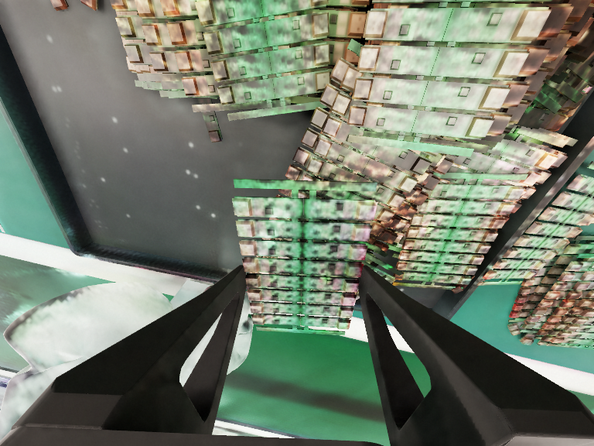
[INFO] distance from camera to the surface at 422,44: 9.0 centimetres
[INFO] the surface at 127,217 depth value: 21.1 centimetres
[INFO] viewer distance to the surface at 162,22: 11.4 centimetres
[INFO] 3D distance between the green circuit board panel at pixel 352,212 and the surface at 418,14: 8.6 centimetres
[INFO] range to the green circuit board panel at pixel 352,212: 9.3 centimetres
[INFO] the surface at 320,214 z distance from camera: 9.5 centimetres
